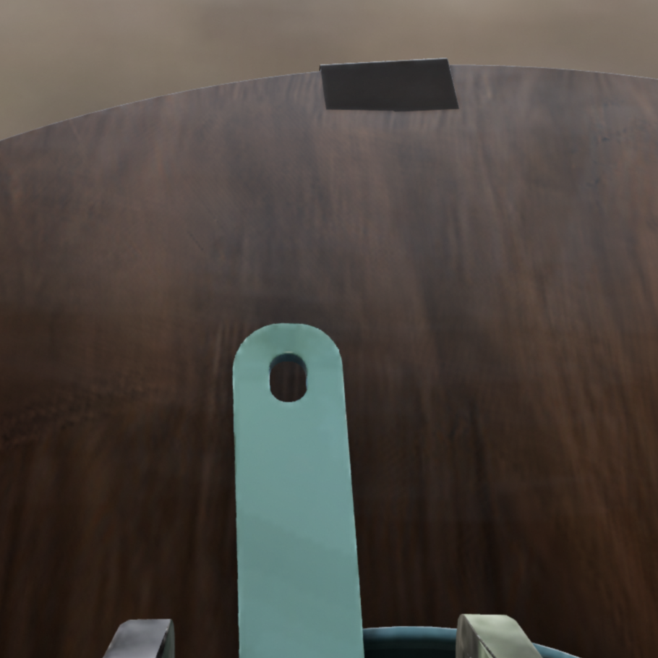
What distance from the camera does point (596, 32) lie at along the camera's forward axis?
2.389 ft

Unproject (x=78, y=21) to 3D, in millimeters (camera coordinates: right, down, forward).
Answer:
(-228, -280, 738)

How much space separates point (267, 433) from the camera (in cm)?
16.2

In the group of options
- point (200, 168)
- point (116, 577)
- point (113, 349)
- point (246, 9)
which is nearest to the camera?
point (116, 577)

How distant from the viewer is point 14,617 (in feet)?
0.71

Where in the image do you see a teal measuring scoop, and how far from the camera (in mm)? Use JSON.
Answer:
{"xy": [310, 570], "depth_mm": 153}

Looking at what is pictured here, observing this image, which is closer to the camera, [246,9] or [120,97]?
[246,9]

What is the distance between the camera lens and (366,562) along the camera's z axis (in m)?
0.23

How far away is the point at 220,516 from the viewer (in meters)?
0.23

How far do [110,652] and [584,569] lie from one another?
0.553 feet

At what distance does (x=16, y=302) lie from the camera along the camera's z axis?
0.858 feet

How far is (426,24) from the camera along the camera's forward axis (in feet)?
2.38

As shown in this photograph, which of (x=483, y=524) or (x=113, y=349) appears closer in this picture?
(x=483, y=524)

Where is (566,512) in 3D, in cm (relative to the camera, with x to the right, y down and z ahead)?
(6.5, 5.1, 23.5)

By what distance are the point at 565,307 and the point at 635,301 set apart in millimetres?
23

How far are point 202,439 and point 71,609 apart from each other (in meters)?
0.06

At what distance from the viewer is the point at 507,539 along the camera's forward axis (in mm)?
231

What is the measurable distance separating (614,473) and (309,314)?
101 millimetres
